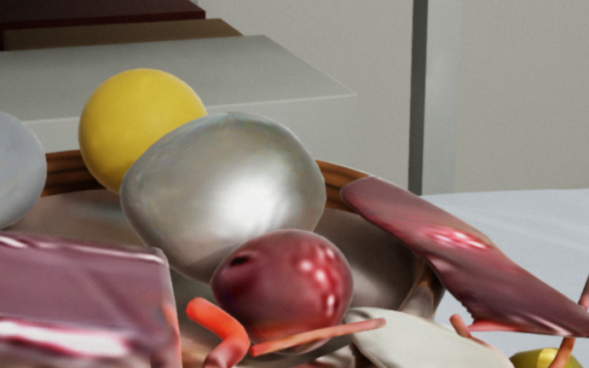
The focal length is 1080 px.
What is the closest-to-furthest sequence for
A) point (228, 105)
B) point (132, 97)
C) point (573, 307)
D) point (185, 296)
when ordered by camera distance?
point (573, 307) < point (185, 296) < point (132, 97) < point (228, 105)

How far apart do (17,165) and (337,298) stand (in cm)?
12.3

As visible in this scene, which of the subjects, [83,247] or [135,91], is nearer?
[83,247]

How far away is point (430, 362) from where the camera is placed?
9.48 inches

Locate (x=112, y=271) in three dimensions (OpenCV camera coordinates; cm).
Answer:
(-4.2, 2.0, 25.0)

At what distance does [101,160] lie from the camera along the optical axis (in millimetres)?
344

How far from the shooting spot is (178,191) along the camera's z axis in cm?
26.8

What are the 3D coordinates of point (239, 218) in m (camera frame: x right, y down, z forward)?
(-0.014, 0.009, 0.269)

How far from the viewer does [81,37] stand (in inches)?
47.93

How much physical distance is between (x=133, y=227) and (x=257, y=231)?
0.116ft

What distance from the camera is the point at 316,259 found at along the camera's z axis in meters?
0.246

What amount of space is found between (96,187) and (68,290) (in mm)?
160

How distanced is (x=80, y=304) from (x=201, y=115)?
13.0 centimetres

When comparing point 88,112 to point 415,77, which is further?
point 415,77

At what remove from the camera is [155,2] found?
56.91 inches

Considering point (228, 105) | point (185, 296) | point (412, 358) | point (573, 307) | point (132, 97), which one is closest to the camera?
point (412, 358)

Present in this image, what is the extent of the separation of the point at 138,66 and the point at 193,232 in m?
0.753

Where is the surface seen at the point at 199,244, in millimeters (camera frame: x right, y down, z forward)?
(-24, 15, 271)

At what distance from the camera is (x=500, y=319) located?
25.3 cm

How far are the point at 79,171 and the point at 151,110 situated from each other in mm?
67

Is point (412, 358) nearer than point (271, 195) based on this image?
Yes

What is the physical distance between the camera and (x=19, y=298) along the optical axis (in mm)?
236

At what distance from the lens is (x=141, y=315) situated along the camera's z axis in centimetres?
22.8
